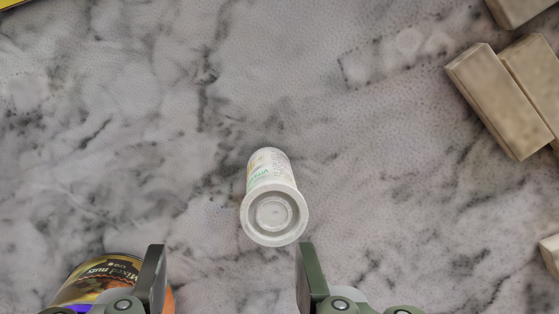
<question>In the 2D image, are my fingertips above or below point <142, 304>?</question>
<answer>above</answer>
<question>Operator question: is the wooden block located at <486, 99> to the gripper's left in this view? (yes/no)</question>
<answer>no</answer>
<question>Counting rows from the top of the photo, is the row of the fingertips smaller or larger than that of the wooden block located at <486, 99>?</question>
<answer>larger</answer>
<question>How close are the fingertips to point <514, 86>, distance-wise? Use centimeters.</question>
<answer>20.6</answer>
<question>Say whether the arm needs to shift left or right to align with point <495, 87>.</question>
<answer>right</answer>
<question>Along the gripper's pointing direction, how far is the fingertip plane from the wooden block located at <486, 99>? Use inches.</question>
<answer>4.2</answer>
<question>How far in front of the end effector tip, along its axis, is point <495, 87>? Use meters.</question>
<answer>0.106</answer>
